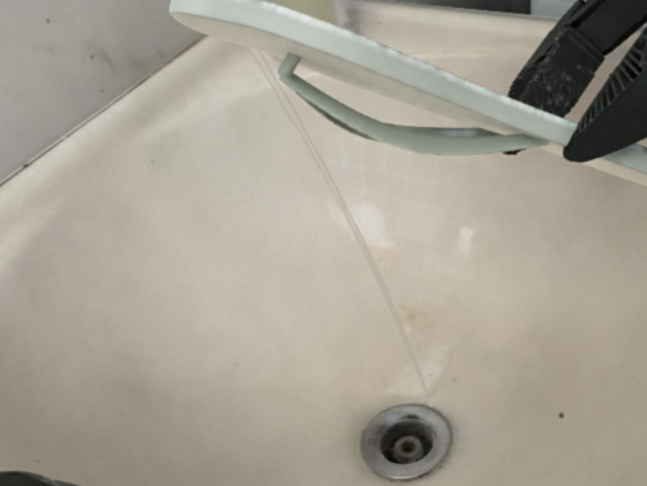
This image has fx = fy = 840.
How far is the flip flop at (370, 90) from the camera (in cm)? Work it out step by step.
Real size: about 15.7 cm
Edges: (169, 8), (517, 150)
Size in the image = sqrt((517 - 169)^2 + (150 - 8)^2) = 376 px
Depth = focal length * real size / size in the image = 840 * 15.7 / 376 = 35.1 cm
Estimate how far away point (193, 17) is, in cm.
32.4
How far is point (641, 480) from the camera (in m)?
0.45
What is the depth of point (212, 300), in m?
0.63
